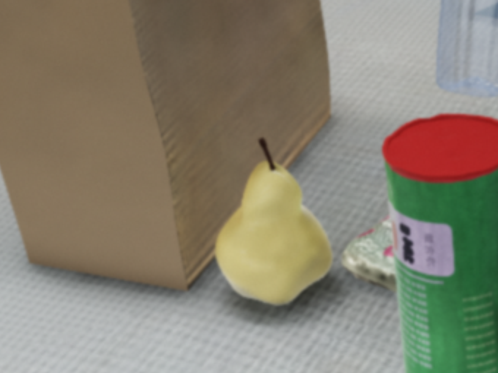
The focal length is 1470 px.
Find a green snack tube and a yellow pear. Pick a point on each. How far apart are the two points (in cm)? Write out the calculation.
Green snack tube: at (470, 250), depth: about 73.0 cm
Yellow pear: at (280, 264), depth: about 95.9 cm
Gap across the image: about 9.4 cm
Depth gap = 95.9 - 73.0 = 22.9 cm
Straight-line distance = sqrt(gap across the image^2 + depth gap^2) = sqrt(9.4^2 + 22.9^2) = 24.8 cm
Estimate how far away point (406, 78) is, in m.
1.277
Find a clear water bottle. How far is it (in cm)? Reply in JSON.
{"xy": [495, 19], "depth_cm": 102.3}
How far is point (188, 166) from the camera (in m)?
1.000
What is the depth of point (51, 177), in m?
1.025
